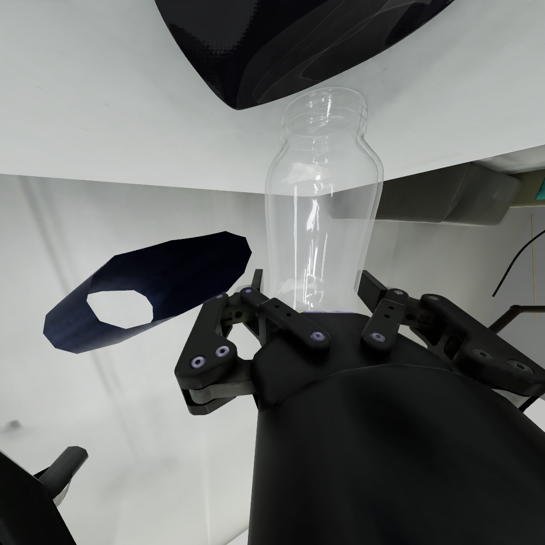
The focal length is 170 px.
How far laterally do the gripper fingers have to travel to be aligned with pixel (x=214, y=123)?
left by 8.0 cm
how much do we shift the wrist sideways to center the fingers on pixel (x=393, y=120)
right by 5.6 cm
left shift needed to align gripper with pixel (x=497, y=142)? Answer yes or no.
no
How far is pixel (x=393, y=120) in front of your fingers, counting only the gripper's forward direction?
1.1 cm
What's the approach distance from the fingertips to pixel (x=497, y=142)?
4.9 cm
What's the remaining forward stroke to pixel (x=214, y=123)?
1.2 cm
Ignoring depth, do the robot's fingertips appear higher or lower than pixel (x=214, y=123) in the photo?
lower
